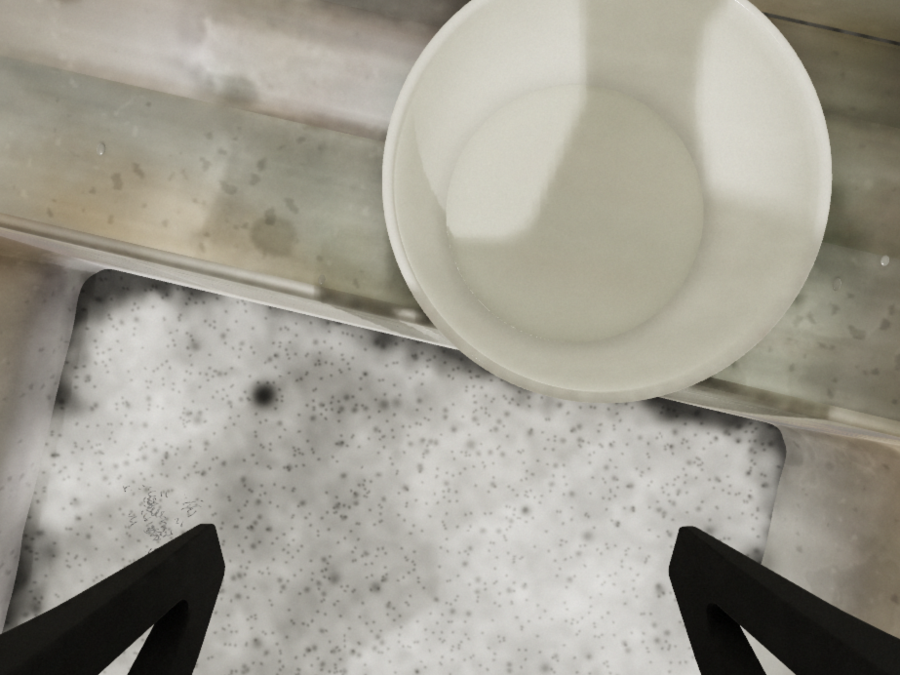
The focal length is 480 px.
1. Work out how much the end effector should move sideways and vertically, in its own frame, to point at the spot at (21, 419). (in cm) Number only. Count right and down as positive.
-21, 5
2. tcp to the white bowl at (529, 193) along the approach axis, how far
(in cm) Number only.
5
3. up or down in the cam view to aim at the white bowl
up
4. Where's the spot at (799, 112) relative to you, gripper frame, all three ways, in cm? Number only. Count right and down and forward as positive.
7, -9, 3
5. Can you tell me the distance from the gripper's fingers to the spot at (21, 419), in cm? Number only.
25
